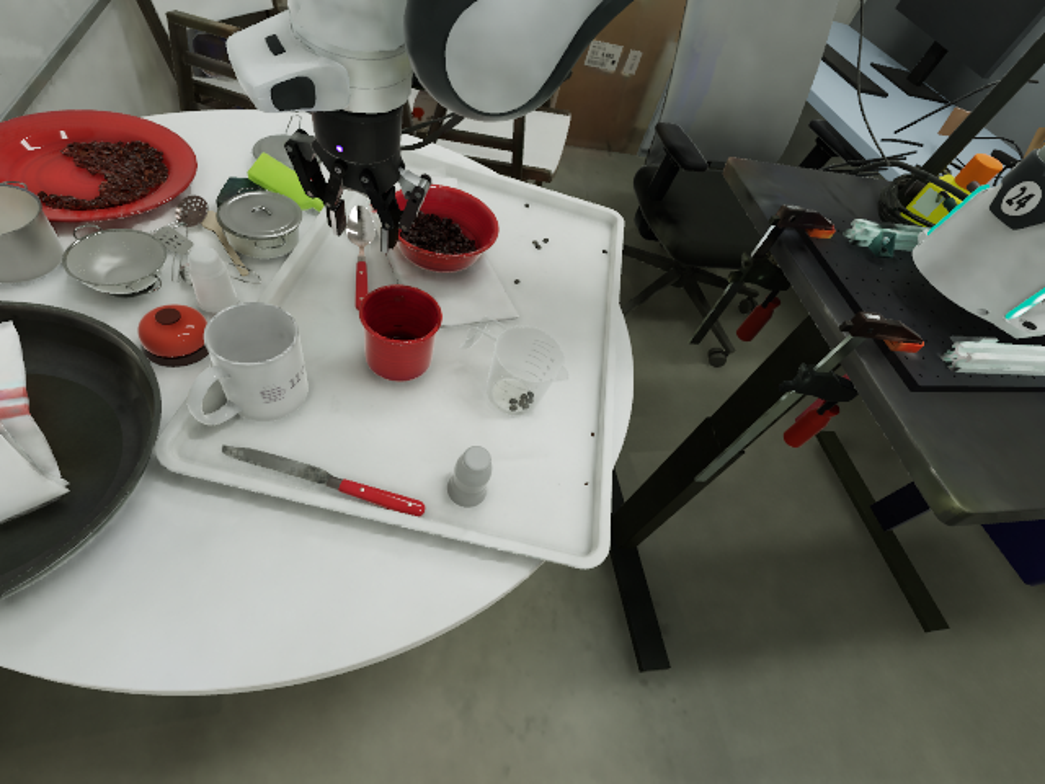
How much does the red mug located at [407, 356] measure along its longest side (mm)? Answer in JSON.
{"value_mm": 113}
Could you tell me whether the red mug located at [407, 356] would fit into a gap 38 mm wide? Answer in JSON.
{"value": false}
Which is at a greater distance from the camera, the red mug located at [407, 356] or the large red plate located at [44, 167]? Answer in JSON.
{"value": "large red plate"}
